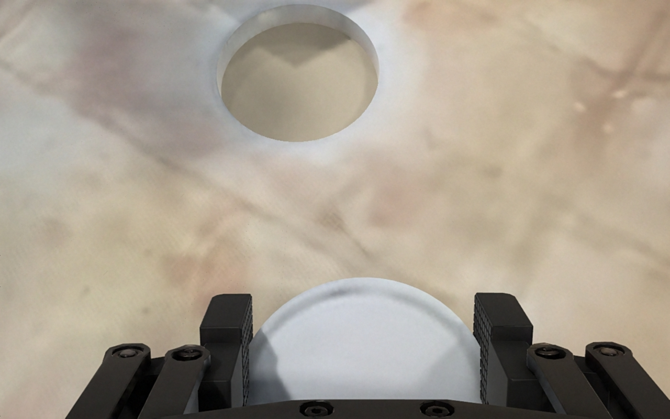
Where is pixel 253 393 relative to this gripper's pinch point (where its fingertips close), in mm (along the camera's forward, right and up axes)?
(-4, -22, -9)

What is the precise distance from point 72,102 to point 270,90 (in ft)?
0.20

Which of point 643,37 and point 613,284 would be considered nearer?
point 613,284

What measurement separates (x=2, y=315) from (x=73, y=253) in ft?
0.08

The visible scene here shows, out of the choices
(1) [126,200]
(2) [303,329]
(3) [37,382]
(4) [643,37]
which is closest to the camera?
(2) [303,329]

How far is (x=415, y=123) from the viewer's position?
243 mm

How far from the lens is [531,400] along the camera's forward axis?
131 mm

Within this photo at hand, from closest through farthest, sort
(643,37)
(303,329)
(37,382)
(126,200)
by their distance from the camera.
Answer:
(303,329) → (37,382) → (126,200) → (643,37)

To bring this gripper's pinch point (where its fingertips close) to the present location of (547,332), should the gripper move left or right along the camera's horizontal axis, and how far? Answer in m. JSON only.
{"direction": "right", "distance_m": 0.052}

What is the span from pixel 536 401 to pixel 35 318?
5.76 inches

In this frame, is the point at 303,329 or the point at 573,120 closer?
the point at 303,329

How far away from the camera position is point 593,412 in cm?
11.3

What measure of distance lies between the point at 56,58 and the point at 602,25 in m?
0.17

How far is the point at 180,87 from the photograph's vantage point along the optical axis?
0.25m

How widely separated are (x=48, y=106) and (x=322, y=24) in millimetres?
93

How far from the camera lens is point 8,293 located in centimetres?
22.3

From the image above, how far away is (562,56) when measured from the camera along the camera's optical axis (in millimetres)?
252

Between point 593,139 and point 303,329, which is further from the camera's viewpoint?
point 593,139

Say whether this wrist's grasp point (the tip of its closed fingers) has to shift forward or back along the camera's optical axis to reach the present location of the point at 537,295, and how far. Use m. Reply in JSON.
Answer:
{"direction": "forward", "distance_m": 0.062}

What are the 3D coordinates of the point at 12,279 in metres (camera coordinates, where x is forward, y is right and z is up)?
(0.225, -0.091, -0.020)

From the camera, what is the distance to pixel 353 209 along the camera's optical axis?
23.2cm

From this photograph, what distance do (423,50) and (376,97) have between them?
2.3 cm

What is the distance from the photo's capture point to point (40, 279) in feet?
0.74

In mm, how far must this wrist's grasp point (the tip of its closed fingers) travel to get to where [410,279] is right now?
66

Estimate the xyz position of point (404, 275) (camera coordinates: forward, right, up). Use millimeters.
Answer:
(224, 19, -19)

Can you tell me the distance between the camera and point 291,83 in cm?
26.1

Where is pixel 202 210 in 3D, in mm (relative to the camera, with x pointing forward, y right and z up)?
(233, -39, 0)
